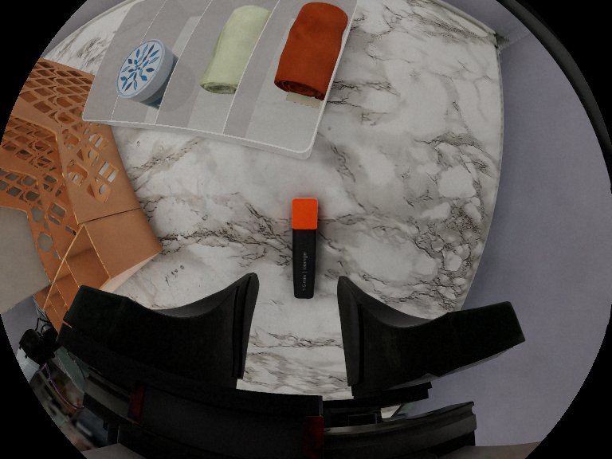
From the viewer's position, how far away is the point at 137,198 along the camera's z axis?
0.216m

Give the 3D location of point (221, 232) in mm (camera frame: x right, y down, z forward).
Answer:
(-90, 3, 222)

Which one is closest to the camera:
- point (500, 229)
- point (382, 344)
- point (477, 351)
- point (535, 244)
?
point (477, 351)

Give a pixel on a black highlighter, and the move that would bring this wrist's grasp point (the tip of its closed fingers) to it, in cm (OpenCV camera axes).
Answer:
(304, 285), offset (0.4, 3.0, 7.7)

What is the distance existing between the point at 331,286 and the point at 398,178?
136 mm

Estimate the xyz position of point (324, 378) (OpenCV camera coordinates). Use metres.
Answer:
(0.027, 0.216, 0.266)

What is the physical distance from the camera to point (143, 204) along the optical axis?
217 millimetres

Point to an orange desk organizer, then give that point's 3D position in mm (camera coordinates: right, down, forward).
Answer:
(115, 255), at (-185, 25, 154)

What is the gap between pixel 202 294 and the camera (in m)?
0.240

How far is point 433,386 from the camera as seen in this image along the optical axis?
28.2 cm

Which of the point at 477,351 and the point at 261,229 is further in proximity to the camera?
the point at 261,229

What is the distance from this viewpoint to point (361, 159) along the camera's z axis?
20.4 centimetres

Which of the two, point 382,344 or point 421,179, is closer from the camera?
point 382,344

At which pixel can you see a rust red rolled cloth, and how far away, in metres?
(302,76), 0.153 metres

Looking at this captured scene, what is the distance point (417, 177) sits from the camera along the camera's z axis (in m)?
0.206

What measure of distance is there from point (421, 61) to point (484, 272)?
30.2cm

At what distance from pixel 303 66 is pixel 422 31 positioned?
18.4cm

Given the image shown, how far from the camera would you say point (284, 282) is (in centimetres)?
23.3

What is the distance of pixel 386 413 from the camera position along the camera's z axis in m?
0.294
